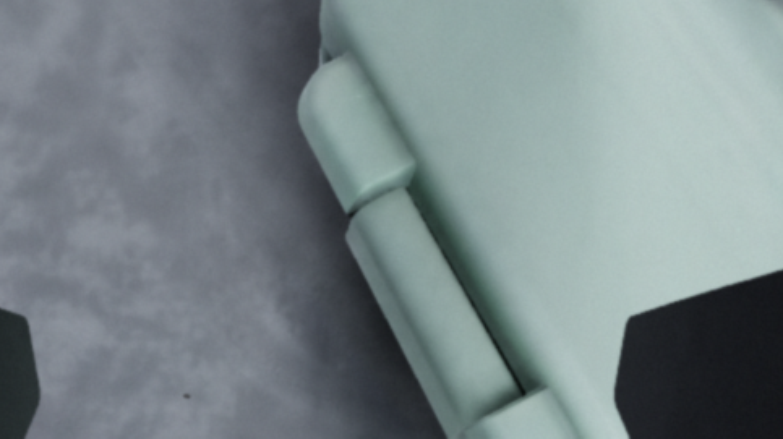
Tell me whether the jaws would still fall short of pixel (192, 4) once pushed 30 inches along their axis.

No

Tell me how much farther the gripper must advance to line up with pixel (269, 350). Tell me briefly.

Looks like 7.9 inches.

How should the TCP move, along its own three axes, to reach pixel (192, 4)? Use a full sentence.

The gripper should go 2.4 inches left, 2.0 inches down and 12.5 inches forward.

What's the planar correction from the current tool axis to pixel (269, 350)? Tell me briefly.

You'd move 0.9 inches left and 6.2 inches down.

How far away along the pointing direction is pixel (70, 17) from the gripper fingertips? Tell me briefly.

About 12.3 inches, forward only.

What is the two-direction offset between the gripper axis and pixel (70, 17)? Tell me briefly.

It's 4.6 inches left and 2.2 inches down.

